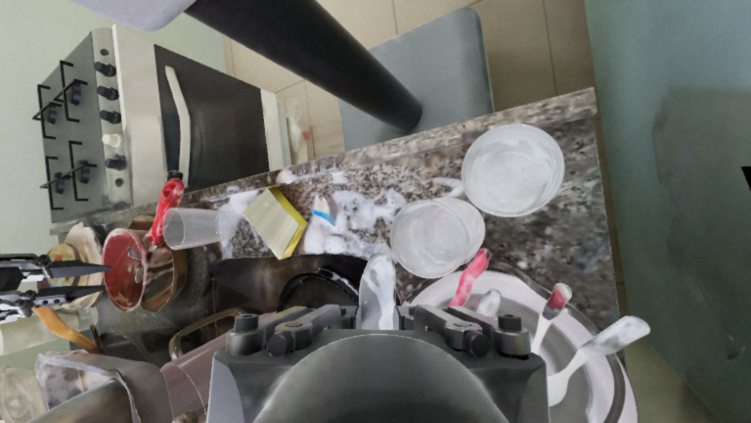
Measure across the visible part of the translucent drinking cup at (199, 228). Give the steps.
Physical span ≈ 6.2 cm
Opposite edges: (199, 208), (199, 245)
Apparent span = 245 − 208 = 37 px
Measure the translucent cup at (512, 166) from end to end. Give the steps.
Physical span ≈ 6.6 cm
Opposite edges: (512, 123), (512, 217)
Apparent span = 217 − 123 = 94 px
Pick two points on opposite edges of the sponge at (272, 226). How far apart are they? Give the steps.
Physical span ≈ 7.5 cm
Opposite edges: (260, 237), (294, 208)
Apparent span = √((294 − 260)² + (237 − 208)²) = 45 px
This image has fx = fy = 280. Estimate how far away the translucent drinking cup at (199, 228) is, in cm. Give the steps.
Distance from the camera = focal length × physical span ÷ apparent span = 280 × 6.2 ÷ 37 = 46.9 cm
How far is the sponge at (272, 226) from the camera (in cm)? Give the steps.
Distance from the camera = focal length × physical span ÷ apparent span = 280 × 7.5 ÷ 45 = 46.7 cm
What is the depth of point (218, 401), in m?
0.069
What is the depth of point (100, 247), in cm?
73.2
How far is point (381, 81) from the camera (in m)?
0.691
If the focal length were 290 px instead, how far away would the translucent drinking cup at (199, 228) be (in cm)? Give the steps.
Distance from the camera = focal length × physical span ÷ apparent span = 290 × 6.2 ÷ 37 = 48.6 cm
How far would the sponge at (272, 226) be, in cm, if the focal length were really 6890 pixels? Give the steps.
Distance from the camera = focal length × physical span ÷ apparent span = 6890 × 7.5 ÷ 45 = 1148.3 cm
